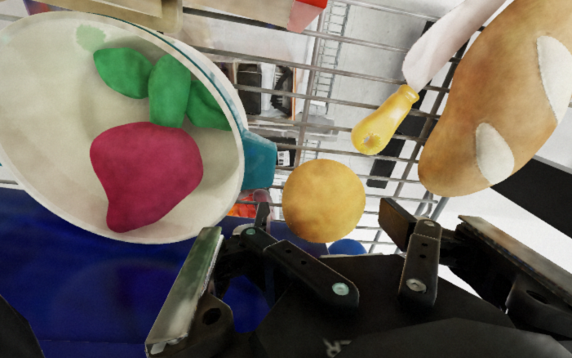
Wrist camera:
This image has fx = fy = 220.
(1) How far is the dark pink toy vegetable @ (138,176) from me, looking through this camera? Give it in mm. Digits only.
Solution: 132
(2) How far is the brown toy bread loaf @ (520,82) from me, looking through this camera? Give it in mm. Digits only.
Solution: 116
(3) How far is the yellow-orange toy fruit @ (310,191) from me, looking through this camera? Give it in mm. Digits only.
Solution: 144
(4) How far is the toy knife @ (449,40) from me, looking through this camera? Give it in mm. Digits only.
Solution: 144
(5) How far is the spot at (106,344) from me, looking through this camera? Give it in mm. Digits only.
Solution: 98
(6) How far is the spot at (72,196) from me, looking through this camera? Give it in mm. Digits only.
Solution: 146
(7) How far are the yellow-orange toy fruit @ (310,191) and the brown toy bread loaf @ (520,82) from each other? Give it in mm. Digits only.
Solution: 129
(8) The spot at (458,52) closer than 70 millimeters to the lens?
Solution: no
